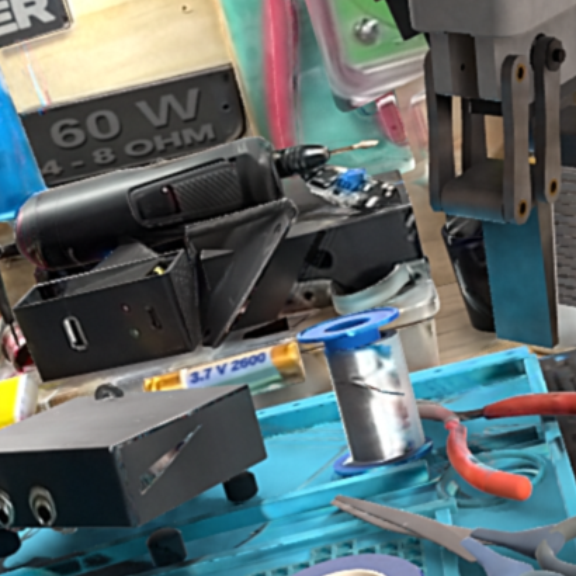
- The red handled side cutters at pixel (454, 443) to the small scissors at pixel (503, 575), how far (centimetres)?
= 10.4
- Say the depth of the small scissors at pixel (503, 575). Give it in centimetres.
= 47.7
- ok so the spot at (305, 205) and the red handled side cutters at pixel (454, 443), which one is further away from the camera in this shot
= spot at (305, 205)
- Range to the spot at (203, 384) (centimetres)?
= 67.8
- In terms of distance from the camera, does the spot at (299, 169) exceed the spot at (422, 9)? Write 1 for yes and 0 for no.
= 1
